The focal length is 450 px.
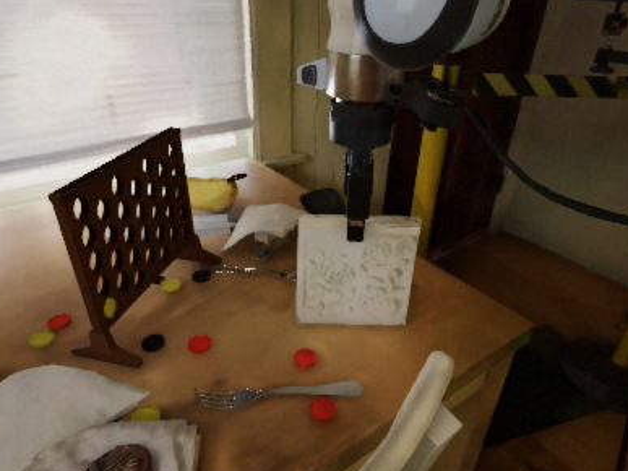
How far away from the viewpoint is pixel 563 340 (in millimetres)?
1723

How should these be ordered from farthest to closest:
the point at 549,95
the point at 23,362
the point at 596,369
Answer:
the point at 596,369, the point at 549,95, the point at 23,362

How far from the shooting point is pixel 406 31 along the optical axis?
13.64 inches

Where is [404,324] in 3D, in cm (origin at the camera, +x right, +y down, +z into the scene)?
(13.7, 13.4, 66.9)

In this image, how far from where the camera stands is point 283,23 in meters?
1.233

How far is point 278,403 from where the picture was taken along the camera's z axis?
1.771 feet

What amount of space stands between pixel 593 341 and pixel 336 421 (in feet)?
5.017

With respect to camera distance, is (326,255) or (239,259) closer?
(326,255)

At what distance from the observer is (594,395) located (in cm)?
146.5

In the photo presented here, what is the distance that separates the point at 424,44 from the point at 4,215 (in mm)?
969

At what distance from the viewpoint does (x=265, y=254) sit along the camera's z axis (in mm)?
827

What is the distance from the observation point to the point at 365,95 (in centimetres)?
48.2

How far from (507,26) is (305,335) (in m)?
1.747

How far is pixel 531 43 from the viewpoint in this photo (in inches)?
77.95

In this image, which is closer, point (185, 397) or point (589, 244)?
point (185, 397)

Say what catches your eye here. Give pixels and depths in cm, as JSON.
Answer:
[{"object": "white napkin", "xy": [5, 431], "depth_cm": 46.8}, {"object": "silver fork", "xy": [343, 388], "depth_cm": 55.6}, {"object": "brown game rack", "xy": [91, 189], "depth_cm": 52.2}]

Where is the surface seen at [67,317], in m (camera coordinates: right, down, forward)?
(-0.371, 0.124, 0.665)

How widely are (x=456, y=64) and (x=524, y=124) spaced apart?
131.0 centimetres
